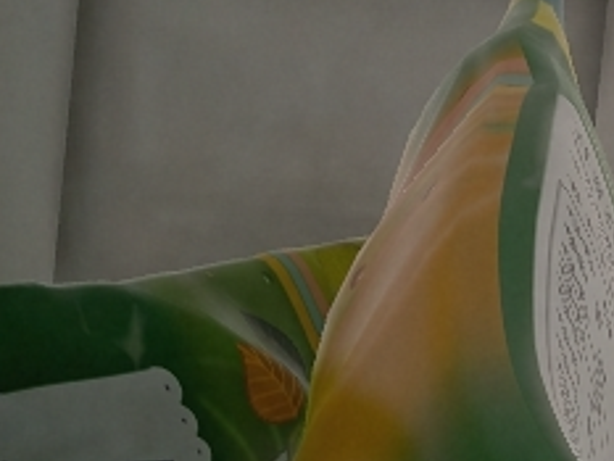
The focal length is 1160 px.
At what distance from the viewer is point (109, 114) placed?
24.7 cm

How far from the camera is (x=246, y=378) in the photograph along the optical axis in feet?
0.51

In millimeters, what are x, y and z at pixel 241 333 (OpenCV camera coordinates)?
(-8, 14, 160)

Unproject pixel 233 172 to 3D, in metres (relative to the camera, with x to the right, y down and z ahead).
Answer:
(-0.014, -0.012, 0.246)

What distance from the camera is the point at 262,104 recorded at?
0.808 ft

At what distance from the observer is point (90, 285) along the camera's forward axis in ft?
0.49

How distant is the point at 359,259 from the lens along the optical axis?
79mm

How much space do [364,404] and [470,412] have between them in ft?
0.05

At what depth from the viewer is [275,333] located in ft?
0.56

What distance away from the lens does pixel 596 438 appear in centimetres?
6.2

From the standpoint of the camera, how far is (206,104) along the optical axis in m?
0.25

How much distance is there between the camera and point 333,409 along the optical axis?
0.212ft

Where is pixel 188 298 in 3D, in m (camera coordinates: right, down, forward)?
(-0.015, 0.009, 0.158)
